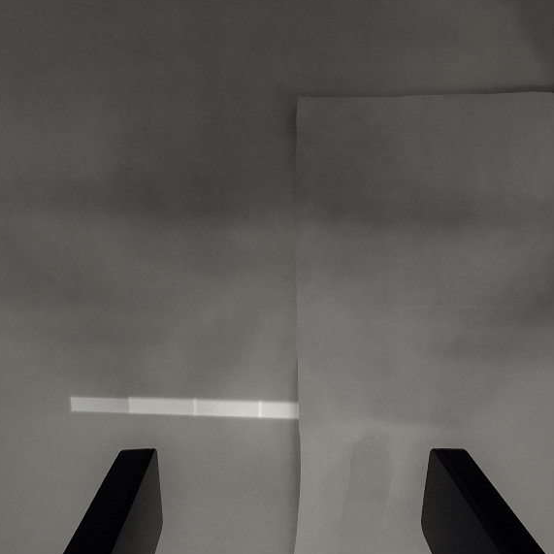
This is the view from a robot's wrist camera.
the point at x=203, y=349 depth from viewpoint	9.2cm
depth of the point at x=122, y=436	9.8cm
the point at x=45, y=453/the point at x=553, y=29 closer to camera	the point at x=553, y=29
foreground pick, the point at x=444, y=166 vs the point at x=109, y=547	the point at x=109, y=547
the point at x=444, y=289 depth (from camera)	8.7cm
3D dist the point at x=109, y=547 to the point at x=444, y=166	9.2cm
